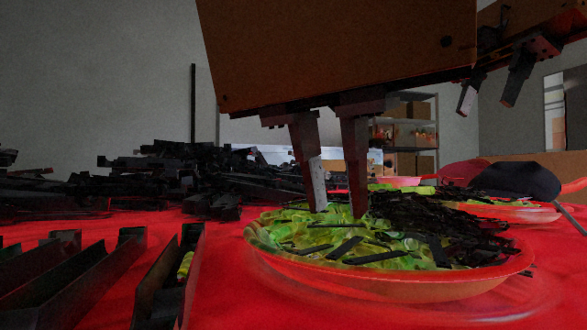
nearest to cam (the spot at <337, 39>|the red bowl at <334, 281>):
the spot at <337, 39>
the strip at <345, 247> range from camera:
6.9 inches
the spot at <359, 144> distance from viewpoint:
5.7 inches
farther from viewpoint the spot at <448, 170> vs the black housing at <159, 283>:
the spot at <448, 170>
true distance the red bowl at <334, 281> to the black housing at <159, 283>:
4.5 inches
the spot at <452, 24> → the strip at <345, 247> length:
5.6 inches
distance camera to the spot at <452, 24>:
3.8 inches
